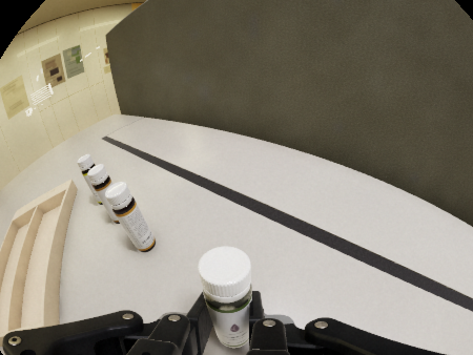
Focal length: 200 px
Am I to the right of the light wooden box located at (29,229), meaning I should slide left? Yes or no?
yes
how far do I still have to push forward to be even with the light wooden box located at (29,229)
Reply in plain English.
The forward distance from the fingertips along the gripper's pointing direction to the light wooden box located at (29,229) is 2.7 inches.
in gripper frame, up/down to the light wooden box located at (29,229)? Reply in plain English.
Measured in the wrist cam image, the light wooden box located at (29,229)'s vertical distance from the end effector's aim line is 1.0 inches up.
